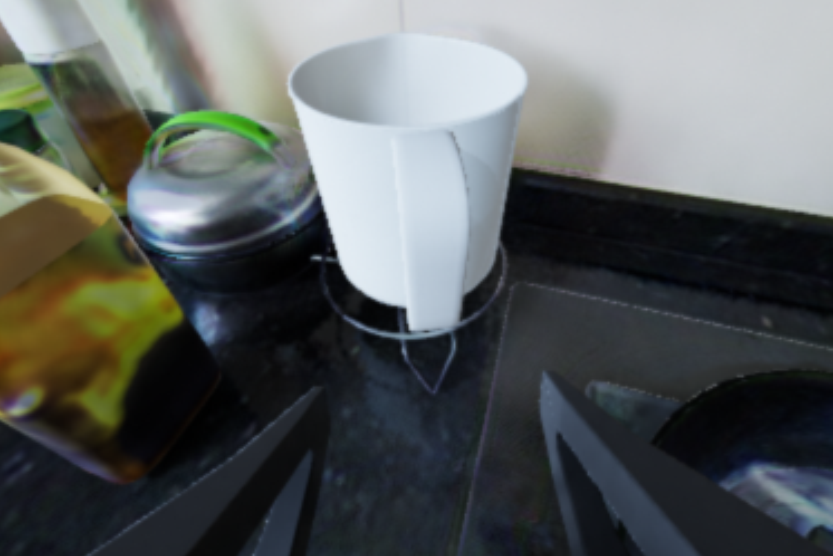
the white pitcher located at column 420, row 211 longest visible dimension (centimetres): 17.1
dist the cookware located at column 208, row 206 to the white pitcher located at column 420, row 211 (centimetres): 18.6
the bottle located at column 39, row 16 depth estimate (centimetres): 28.6
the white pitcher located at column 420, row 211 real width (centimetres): 10.7
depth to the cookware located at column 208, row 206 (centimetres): 26.1
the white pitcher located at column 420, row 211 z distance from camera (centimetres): 14.5
